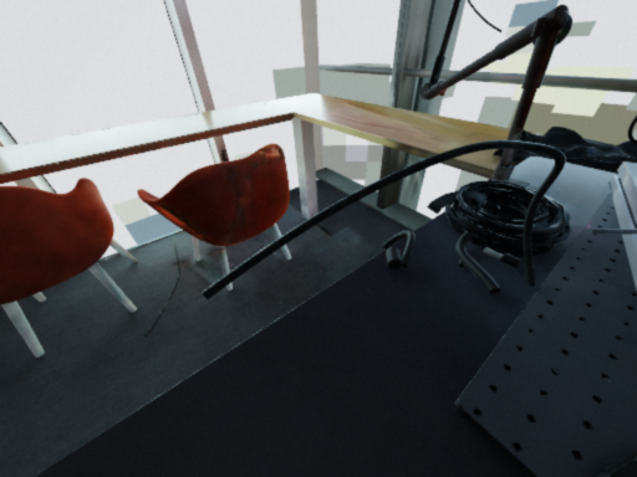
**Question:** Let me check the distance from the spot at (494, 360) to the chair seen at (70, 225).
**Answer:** About 134.3 cm apart.

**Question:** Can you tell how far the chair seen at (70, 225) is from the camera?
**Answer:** Somewhere near 95.9 cm.

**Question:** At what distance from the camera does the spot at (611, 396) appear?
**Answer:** Looks like 18.6 cm.

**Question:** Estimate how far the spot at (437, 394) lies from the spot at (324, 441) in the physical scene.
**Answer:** I'd say 9.7 cm.

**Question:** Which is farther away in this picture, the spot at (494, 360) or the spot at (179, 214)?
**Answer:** The spot at (179, 214) sits farther back.

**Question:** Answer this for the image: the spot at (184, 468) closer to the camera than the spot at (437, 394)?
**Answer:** yes

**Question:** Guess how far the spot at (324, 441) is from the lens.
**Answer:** About 18.0 cm.

